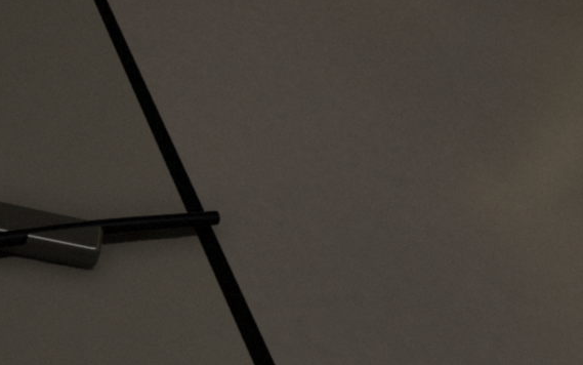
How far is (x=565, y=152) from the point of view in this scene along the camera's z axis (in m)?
0.363

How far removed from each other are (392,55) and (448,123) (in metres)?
0.059

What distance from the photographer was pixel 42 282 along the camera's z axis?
0.167 m

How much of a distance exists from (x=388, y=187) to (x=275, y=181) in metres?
0.052

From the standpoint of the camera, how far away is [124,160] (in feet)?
0.709

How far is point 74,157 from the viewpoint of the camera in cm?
20.8

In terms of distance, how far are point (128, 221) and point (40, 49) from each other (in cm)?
9.7

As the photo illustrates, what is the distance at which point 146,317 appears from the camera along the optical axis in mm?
171

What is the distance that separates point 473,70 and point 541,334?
0.208 meters

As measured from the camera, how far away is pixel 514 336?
22.6 centimetres

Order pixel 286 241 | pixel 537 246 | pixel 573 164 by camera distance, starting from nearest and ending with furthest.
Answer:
1. pixel 286 241
2. pixel 537 246
3. pixel 573 164

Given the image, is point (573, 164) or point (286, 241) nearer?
point (286, 241)

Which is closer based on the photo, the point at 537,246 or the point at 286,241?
the point at 286,241

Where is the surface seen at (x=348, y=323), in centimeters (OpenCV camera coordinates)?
(1.7, 4.3, 19.9)

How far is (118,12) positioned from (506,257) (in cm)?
19.0

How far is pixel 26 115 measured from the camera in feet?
0.702

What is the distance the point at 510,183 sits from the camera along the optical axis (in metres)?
0.311

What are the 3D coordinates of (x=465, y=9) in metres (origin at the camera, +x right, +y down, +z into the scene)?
(0.123, -0.121, 0.487)

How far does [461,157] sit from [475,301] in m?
0.096

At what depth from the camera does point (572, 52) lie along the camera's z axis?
0.510 metres

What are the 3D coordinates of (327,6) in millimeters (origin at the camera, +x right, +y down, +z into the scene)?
(20, -99, 388)

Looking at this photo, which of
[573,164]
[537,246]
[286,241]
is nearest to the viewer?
[286,241]
